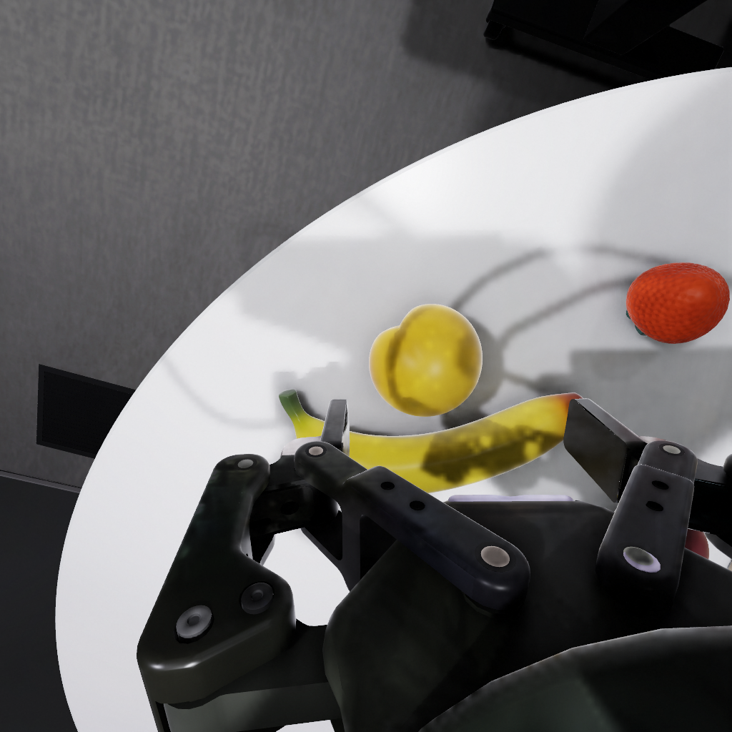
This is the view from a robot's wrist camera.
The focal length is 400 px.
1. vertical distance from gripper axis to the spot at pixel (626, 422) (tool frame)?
0.049 metres down in the wrist view.
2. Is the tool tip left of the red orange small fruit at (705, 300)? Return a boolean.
True
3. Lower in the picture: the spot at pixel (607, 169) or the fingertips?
In the picture, the fingertips appear lower than the spot at pixel (607, 169).
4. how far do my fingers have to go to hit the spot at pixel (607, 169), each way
To get to the spot at pixel (607, 169): 0.092 metres right, 0.102 metres up and 0.080 metres forward.
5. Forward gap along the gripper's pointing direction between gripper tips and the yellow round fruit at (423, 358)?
Estimated 0.029 metres.
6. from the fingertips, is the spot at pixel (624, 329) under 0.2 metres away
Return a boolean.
True
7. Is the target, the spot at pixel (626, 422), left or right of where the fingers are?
Right, that's it.
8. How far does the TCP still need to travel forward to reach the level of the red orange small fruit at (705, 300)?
Around 0.033 metres forward.
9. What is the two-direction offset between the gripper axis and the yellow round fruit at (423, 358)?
Aligning the claw with the yellow round fruit at (423, 358) in the gripper frame takes 0.009 metres left and 0.012 metres up.
